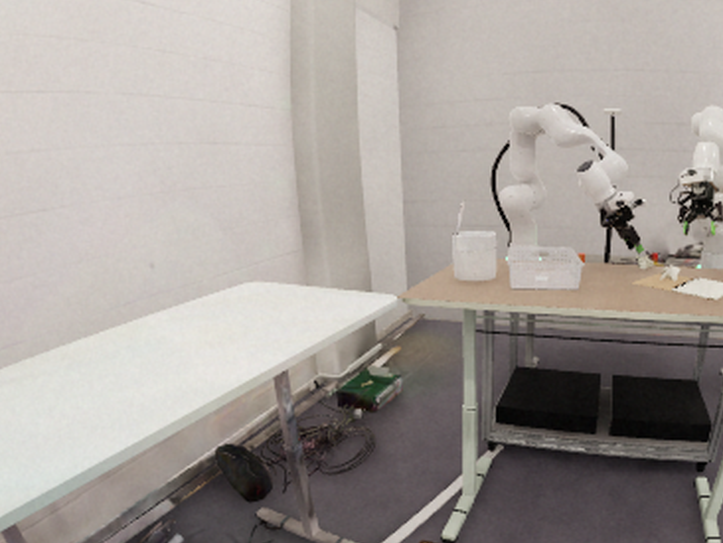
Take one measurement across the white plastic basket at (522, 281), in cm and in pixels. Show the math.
True span ≈ 20.0 cm
Opposite edges: (510, 268), (582, 268)
Span in pixels = 582 − 510 = 72 px
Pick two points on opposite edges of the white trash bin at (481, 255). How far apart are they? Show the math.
True span ≈ 12.9 cm
Opposite edges: (452, 239), (495, 239)
Span in pixels = 495 − 452 = 43 px
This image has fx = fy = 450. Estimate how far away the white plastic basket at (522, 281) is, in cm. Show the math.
Distance = focal length × true span / span in pixels = 450 × 20.0 / 72 = 125.0 cm
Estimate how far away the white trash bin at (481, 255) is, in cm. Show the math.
Distance = focal length × true span / span in pixels = 450 × 12.9 / 43 = 135.0 cm
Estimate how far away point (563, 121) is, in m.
1.529
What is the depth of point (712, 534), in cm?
118.6
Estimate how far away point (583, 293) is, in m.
1.173
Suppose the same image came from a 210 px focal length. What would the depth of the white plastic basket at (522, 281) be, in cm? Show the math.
Distance = focal length × true span / span in pixels = 210 × 20.0 / 72 = 58.3 cm
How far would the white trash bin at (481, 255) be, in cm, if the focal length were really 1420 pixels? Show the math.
Distance = focal length × true span / span in pixels = 1420 × 12.9 / 43 = 426.0 cm
